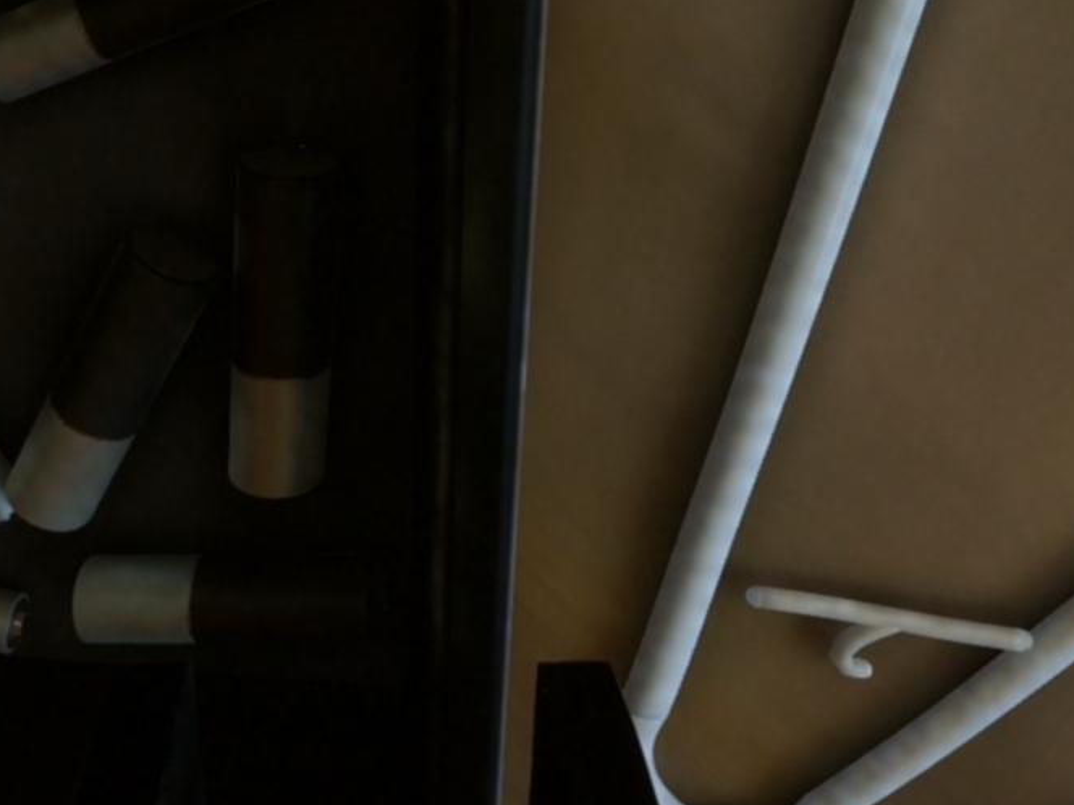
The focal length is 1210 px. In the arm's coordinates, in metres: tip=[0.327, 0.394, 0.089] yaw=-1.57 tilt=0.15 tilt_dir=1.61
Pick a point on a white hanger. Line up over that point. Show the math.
White hanger: pixel (710, 529)
Spot straight below the gripper: (436, 402)
Error right in the picture ≈ 0.041 m
Error up in the picture ≈ -0.017 m
Picture right, in the arm's axes = (cos(yaw), sin(yaw)) = (cos(-1.57), sin(-1.57)) = (0.001, -1.000)
Picture up, in the arm's axes = (-sin(yaw), cos(yaw)) = (1.000, 0.001)
Move = error right * picture right + error up * picture up = 0.041 * (0.001, -1.000) + (-0.017) * (1.000, 0.001) = (-0.017, -0.041) m
New position = tip + move = (0.327, 0.394) + (-0.017, -0.041) = (0.310, 0.353) m
Distance to move = sqrt((-0.017)^2 + (-0.041)^2) = 0.044 m
Already lined up (within 0.02 m)? 0.044 >= 0.02, so no
